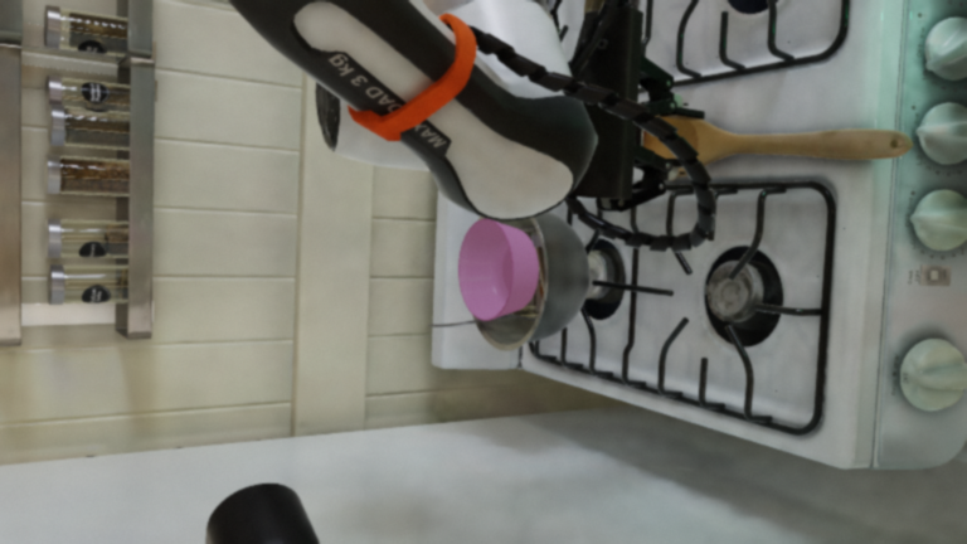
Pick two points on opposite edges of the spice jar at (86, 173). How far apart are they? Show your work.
Actual size ≈ 4.2 cm
Opposite edges: (86, 195), (87, 157)
Apparent size = √((87 − 86)² + (195 − 157)²) = 38 px
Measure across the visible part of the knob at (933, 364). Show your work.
Actual size ≈ 5.9 cm
Opposite edges: (933, 339), (933, 410)
Apparent size = 410 − 339 = 71 px
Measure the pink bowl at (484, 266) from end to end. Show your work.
Actual size ≈ 10.7 cm
Opposite edges: (498, 223), (498, 317)
Apparent size = 317 − 223 = 94 px
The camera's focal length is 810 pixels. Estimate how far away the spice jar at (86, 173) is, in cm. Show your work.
Distance = focal length × actual size / apparent size = 810 × 4.2 / 38 = 89.5 cm
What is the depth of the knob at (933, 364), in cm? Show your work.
Distance = focal length × actual size / apparent size = 810 × 5.9 / 71 = 67.3 cm
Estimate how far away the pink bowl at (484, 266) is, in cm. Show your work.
Distance = focal length × actual size / apparent size = 810 × 10.7 / 94 = 92.2 cm
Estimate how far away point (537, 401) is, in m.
1.304
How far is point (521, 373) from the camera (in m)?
1.284
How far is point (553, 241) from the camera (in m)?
0.891
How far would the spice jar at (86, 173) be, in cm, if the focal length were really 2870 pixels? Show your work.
Distance = focal length × actual size / apparent size = 2870 × 4.2 / 38 = 317.2 cm
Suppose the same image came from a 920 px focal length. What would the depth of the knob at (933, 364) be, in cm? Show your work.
Distance = focal length × actual size / apparent size = 920 × 5.9 / 71 = 76.5 cm
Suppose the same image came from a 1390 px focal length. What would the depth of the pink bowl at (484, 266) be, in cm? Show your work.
Distance = focal length × actual size / apparent size = 1390 × 10.7 / 94 = 158.2 cm
